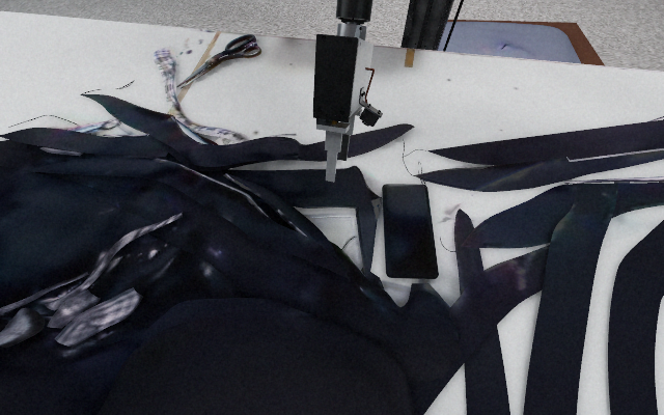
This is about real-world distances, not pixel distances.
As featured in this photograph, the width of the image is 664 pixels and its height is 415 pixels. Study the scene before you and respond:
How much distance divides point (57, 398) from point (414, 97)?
2.380ft

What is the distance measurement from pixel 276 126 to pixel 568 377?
63.1 cm

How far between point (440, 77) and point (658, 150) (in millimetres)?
424

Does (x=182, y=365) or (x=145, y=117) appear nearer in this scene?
(x=182, y=365)

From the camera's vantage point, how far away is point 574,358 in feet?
1.13

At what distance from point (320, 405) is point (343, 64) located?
354 mm

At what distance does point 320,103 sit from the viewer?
289 mm

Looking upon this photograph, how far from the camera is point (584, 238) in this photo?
0.41 m

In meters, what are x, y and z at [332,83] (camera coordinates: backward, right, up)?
(-0.276, 0.001, 0.135)

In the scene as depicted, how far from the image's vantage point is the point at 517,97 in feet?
1.80

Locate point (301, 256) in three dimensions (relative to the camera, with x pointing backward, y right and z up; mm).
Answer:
(-369, -45, -72)

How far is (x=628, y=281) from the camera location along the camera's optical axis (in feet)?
1.26

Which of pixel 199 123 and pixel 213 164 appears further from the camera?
pixel 199 123

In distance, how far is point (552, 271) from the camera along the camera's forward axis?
389 mm

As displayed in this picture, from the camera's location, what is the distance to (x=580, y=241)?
0.41 metres

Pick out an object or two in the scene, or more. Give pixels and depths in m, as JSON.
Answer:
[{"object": "black pointed strap", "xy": [192, 145], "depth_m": 0.489}, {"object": "patterned fabric strip", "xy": [164, 59], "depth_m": 0.657}]

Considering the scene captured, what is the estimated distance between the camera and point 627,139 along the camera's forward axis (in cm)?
48.3

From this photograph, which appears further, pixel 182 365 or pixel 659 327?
pixel 659 327
